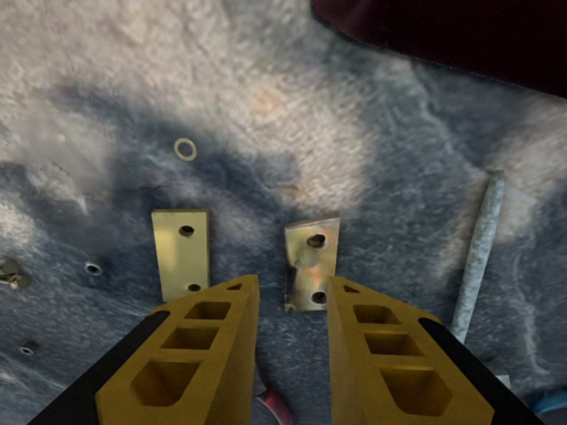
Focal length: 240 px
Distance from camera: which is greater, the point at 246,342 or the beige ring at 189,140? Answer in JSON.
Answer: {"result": "beige ring at 189,140"}
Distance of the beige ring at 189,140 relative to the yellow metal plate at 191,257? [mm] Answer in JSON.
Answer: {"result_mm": 62}
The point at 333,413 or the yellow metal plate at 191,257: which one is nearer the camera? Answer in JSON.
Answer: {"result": "point at 333,413"}
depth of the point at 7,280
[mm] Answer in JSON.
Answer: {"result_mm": 146}
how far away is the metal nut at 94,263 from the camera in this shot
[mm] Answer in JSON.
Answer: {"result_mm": 135}
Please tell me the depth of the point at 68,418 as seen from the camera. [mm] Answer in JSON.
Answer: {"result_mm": 37}
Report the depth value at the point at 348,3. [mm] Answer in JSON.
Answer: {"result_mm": 75}
